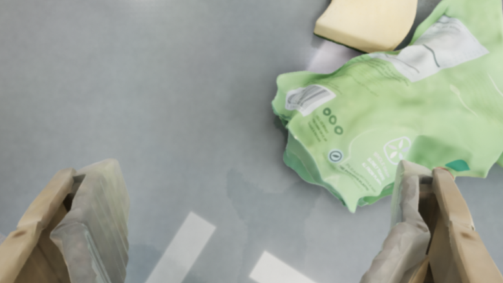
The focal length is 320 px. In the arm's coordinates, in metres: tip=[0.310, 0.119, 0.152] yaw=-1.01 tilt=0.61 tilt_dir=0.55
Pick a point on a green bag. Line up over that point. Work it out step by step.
Green bag: at (408, 110)
Going straight down, the gripper lands at: (272, 175)
Error right in the picture ≈ 0.093 m
Error up in the picture ≈ 0.044 m
Picture right, in the arm's axes = (cos(yaw), sin(yaw)) = (cos(-1.01), sin(-1.01)) = (0.532, -0.847)
Picture up, in the arm's axes = (-sin(yaw), cos(yaw)) = (0.847, 0.532)
Move = error right × picture right + error up × picture up = 0.093 × (0.532, -0.847) + 0.044 × (0.847, 0.532) = (0.087, -0.055) m
Goal = tip + move = (0.310, 0.119) + (0.087, -0.055) = (0.397, 0.064) m
Length of the move = √(0.087² + (-0.055)²) = 0.103 m
Lined up before moving (within 0.02 m)? 0.103 ≥ 0.02, so no
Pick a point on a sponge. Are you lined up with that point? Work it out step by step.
Sponge: at (379, 11)
Going straight down, the gripper lands at: (272, 175)
Error right in the picture ≈ 0.087 m
Error up in the picture ≈ 0.132 m
Picture right, in the arm's axes = (cos(yaw), sin(yaw)) = (cos(-1.01), sin(-1.01)) = (0.532, -0.847)
Picture up, in the arm's axes = (-sin(yaw), cos(yaw)) = (0.847, 0.532)
Move = error right × picture right + error up × picture up = 0.087 × (0.532, -0.847) + 0.132 × (0.847, 0.532) = (0.158, -0.003) m
Goal = tip + move = (0.310, 0.119) + (0.158, -0.003) = (0.468, 0.116) m
Length of the move = √(0.158² + (-0.003)²) = 0.158 m
Lined up (within 0.02 m)? 0.158 ≥ 0.02, so no
